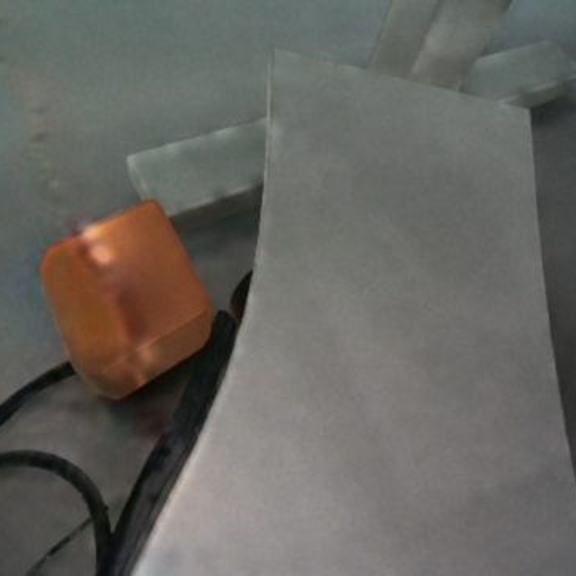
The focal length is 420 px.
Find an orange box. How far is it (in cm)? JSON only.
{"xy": [103, 277], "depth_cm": 24.5}
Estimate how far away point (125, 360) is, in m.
0.226
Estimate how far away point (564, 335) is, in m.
0.346
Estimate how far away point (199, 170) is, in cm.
33.1
